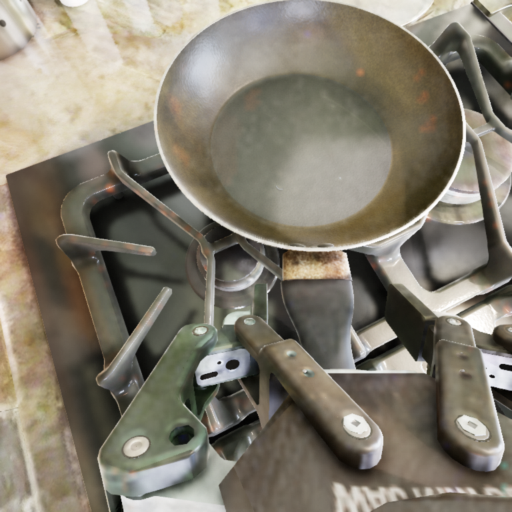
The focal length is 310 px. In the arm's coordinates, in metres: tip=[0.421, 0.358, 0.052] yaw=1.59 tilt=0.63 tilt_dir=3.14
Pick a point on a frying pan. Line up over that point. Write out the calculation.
Frying pan: at (324, 174)
Going straight down, the gripper lands at: (322, 298)
Gap right in the picture ~ 0.011 m
Gap up in the picture ~ 0.097 m
Picture right, in the arm's axes = (cos(yaw), sin(yaw)) = (cos(1.59), sin(1.59)) = (-0.019, 1.000)
Picture up, in the arm's axes = (-sin(yaw), cos(yaw)) = (-1.000, -0.019)
Move = gap right * picture right + gap up * picture up = 0.011 * (-0.019, 1.000) + 0.097 * (-1.000, -0.019) = (-0.097, 0.009) m
Target = tip + move = (0.421, 0.358) + (-0.097, 0.009) = (0.324, 0.367) m
Length of the move = sqrt((-0.097)**2 + 0.009**2) = 0.097 m
Lined up already (within 0.02 m)? 0.097 >= 0.02, so no
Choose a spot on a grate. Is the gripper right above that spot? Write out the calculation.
Grate: at (101, 289)
Going straight down, the gripper lands at: (322, 298)
Gap right in the picture ~ -0.159 m
Gap up in the picture ~ 0.014 m
Picture right, in the arm's axes = (cos(yaw), sin(yaw)) = (cos(1.59), sin(1.59)) = (-0.019, 1.000)
Picture up, in the arm's axes = (-sin(yaw), cos(yaw)) = (-1.000, -0.019)
Move = gap right * picture right + gap up * picture up = -0.159 * (-0.019, 1.000) + 0.014 * (-1.000, -0.019) = (-0.011, -0.159) m
Target = tip + move = (0.421, 0.358) + (-0.011, -0.159) = (0.410, 0.199) m
Length of the move = sqrt((-0.011)**2 + (-0.159)**2) = 0.159 m
Lined up (within 0.02 m)? 0.159 >= 0.02, so no
